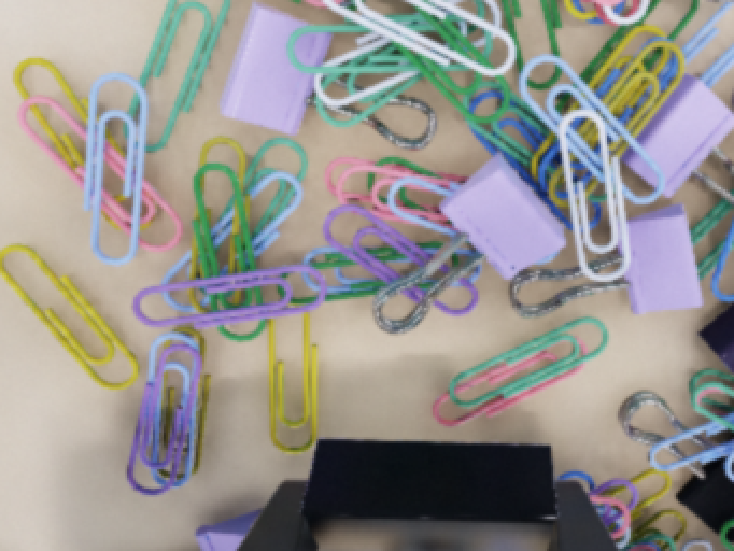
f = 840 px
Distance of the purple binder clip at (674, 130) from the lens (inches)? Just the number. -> 4.7
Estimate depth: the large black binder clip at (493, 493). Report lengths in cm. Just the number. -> 10.7
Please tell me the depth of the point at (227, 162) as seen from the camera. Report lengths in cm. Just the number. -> 13.0
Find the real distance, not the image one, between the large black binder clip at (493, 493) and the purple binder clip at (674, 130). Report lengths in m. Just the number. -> 0.059
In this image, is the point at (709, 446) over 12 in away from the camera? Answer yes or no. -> No.
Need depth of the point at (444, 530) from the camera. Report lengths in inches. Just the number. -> 4.2
